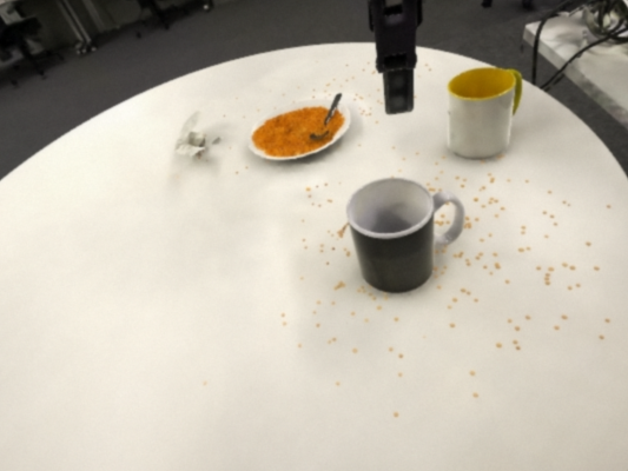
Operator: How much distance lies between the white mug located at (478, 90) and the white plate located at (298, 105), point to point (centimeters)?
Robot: 33.1 cm
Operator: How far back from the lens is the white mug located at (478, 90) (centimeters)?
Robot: 60.7 cm
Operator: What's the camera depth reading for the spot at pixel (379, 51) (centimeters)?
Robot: 27.2 cm
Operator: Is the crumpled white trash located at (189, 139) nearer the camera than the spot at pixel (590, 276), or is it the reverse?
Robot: The spot at pixel (590, 276)
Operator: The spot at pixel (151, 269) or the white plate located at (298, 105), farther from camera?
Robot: The white plate located at (298, 105)
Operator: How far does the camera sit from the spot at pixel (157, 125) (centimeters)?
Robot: 91.7 cm
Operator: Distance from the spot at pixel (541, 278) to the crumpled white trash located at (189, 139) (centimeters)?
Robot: 62.5 cm
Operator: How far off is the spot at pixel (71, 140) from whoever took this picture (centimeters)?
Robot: 96.8 cm
